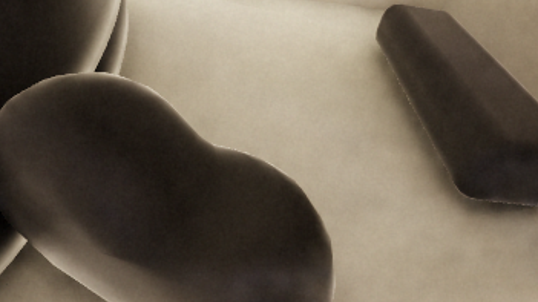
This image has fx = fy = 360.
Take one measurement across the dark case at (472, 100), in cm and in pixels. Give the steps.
Actual size ≈ 5.2 cm
Opposite edges: (423, 128), (515, 78)
Size in the image = √((515 − 423)² + (128 − 78)²) = 105 px
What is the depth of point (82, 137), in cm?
7.1
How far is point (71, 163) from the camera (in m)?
0.069
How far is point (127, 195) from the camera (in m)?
0.072
